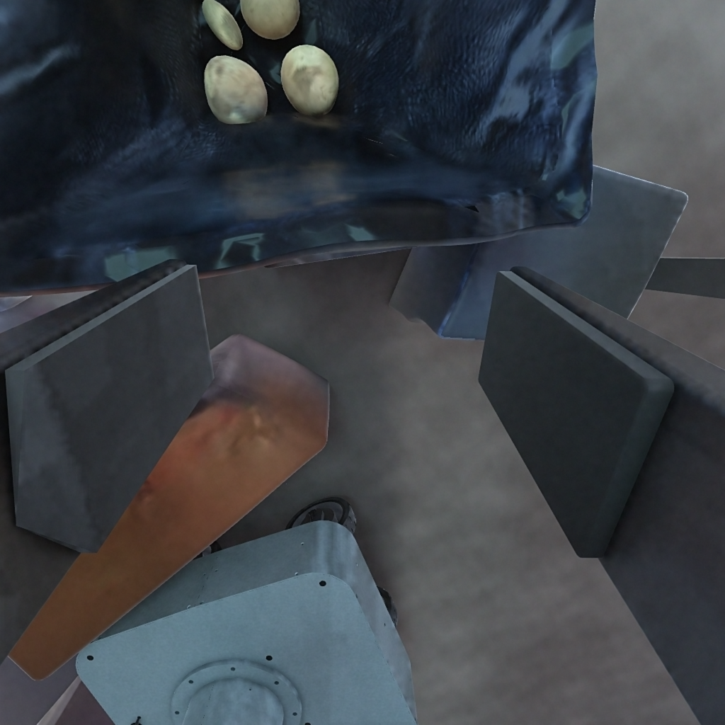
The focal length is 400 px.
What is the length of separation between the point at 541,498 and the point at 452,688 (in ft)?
2.336

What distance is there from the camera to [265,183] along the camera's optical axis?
0.249m

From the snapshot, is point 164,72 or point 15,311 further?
point 15,311

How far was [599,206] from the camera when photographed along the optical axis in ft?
1.085

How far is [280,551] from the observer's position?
77.7 centimetres

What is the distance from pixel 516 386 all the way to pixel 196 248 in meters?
0.172

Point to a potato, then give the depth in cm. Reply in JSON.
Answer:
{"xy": [315, 75], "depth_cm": 28.3}

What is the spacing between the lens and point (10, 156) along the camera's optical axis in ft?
0.620

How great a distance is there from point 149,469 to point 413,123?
11.18 inches

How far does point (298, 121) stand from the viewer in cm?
29.3

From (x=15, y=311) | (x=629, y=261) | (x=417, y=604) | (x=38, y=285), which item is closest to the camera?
(x=38, y=285)

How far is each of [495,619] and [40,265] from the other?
4.564 feet

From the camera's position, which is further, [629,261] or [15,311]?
[15,311]

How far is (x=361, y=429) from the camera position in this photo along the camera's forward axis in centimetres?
101.4

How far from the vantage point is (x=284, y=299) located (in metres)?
0.926

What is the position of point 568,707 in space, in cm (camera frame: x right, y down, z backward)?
(66.1, 110.9, -127.6)

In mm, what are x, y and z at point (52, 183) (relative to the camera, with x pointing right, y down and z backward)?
(-164, -95, -210)

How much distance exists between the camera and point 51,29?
7.76 inches
